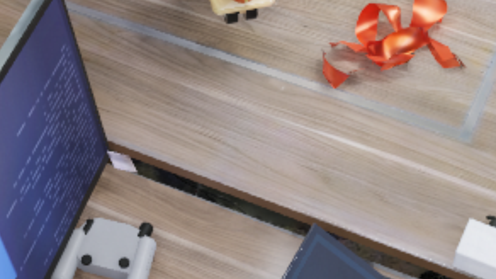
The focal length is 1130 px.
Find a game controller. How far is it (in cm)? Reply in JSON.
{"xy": [107, 256], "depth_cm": 181.1}
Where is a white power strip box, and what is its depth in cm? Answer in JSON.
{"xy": [495, 262], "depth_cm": 175.5}
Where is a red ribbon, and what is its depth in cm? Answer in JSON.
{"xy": [423, 17], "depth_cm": 216.9}
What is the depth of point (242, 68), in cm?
209.3
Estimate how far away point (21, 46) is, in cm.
159.1
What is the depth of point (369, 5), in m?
2.171
